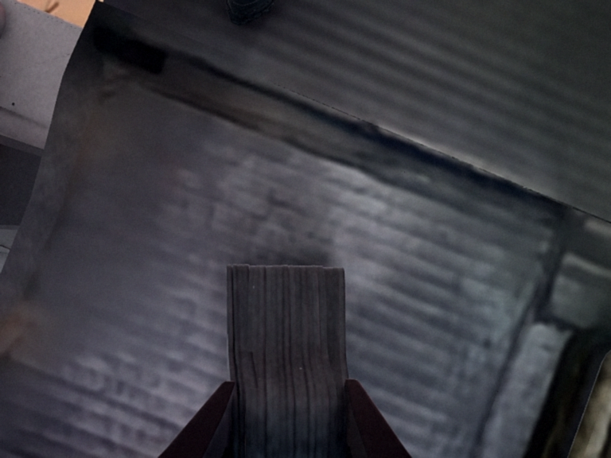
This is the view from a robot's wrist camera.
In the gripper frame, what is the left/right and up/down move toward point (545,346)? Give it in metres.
Right 0.10 meters, down 0.03 meters.

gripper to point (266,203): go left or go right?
Left.

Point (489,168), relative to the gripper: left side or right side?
Right.

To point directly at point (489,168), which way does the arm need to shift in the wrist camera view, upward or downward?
Up.

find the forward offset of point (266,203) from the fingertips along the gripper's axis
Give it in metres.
~0.08 meters.

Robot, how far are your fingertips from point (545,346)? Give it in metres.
~0.12 meters.

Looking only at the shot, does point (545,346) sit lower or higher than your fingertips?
Higher.

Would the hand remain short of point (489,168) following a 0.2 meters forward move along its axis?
No.

